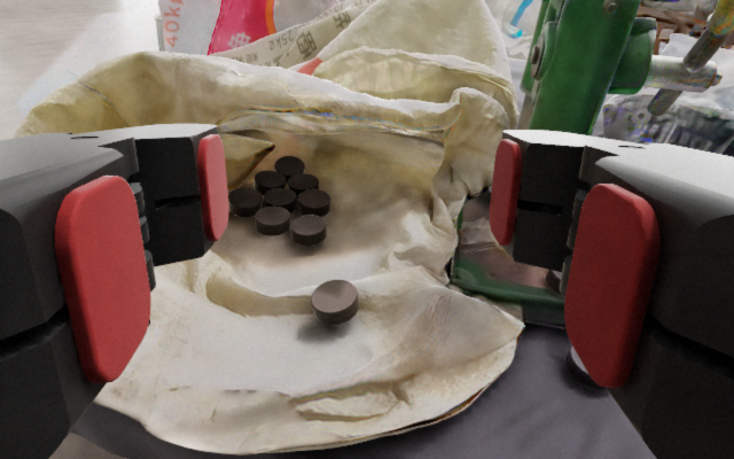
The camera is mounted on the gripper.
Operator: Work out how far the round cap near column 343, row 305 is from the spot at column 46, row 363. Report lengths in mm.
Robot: 237 millimeters
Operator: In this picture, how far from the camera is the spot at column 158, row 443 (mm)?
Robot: 300 millimeters
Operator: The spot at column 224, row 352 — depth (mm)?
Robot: 282 millimeters
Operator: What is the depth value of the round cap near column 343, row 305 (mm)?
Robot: 293 millimeters
